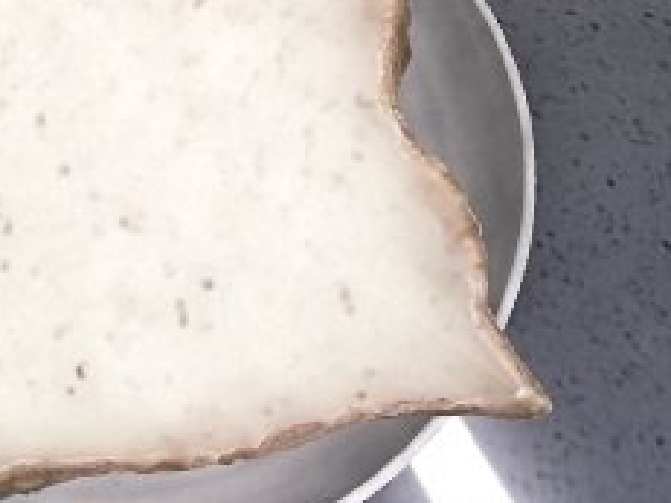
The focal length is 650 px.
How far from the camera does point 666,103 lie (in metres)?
0.204

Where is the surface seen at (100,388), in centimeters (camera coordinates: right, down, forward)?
(-3.2, 1.9, 8.5)

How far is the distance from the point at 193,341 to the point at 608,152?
0.470 feet

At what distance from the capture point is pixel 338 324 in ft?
0.298

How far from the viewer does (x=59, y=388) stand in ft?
0.277

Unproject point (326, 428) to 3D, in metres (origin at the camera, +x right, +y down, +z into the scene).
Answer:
(-0.003, 0.023, 0.093)

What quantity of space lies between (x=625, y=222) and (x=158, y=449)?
0.142 metres

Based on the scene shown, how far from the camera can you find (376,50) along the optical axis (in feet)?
0.293

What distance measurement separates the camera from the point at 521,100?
0.529 ft

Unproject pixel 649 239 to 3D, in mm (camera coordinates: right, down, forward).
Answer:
(69, -5, 192)

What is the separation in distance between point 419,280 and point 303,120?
0.025 metres

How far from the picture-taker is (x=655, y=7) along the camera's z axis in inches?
8.37

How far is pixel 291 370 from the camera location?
90 mm

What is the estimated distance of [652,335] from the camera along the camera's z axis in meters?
0.185

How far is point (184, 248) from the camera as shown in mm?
86
